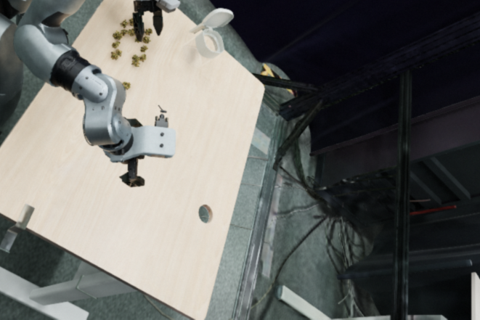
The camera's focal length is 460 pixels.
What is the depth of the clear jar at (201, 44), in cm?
132.3
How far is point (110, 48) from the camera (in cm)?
118.6
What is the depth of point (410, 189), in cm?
232.8
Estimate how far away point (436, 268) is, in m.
2.121
